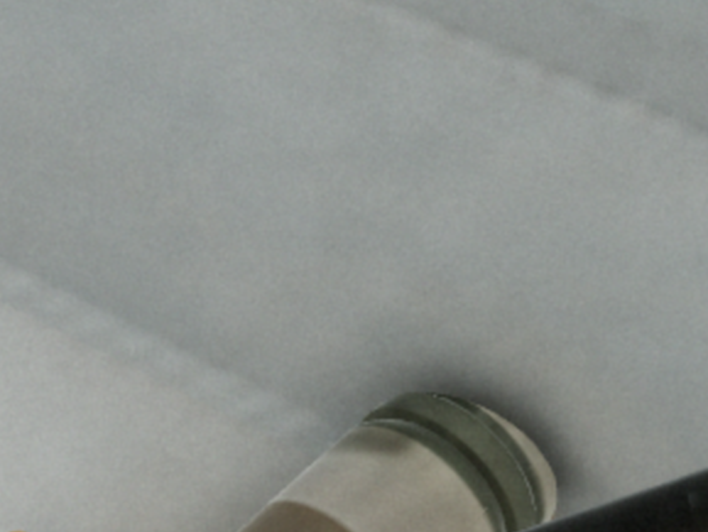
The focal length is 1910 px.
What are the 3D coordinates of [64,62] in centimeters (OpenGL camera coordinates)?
(-4.8, 3.4, -31.4)

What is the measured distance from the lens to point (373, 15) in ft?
0.907

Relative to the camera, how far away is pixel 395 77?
28.2 cm

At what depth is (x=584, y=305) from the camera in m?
0.295

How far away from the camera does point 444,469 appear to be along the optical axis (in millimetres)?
304

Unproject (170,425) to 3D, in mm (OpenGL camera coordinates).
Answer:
(-33, -29, -345)

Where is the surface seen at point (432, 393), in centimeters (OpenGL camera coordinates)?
(1.3, -2.1, -31.6)

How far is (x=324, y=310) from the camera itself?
32.5 centimetres

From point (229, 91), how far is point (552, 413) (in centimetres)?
7.4

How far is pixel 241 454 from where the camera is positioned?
34.2 cm

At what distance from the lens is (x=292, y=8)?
28.3 centimetres

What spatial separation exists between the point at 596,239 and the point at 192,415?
0.095 meters

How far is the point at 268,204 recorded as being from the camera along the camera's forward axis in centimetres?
31.4

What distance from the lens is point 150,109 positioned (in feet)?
1.024
